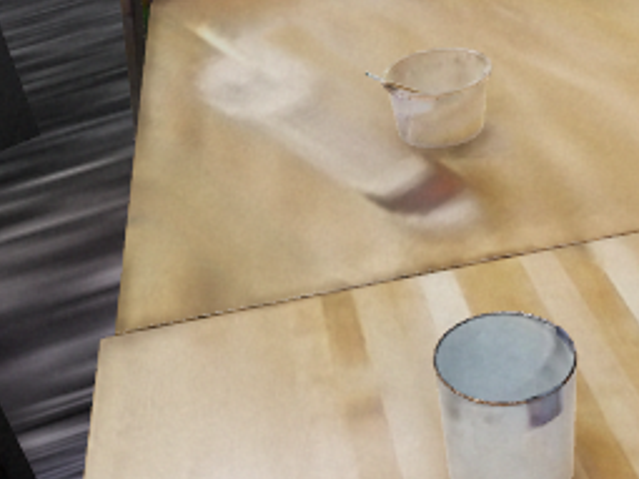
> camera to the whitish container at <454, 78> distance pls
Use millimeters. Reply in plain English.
The distance from the camera to the whitish container at <454, 78> is 917 millimeters.
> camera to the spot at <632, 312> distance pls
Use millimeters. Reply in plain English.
The spot at <632, 312> lies at roughly 642 millimeters from the camera.
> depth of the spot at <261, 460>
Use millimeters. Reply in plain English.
The spot at <261, 460> lies at roughly 578 millimeters from the camera.
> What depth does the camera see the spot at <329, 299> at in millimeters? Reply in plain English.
The camera is separated from the spot at <329, 299> by 707 millimeters.
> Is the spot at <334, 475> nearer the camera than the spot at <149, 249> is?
yep
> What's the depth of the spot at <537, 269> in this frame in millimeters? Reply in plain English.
The spot at <537, 269> has a depth from the camera of 698 millimeters.
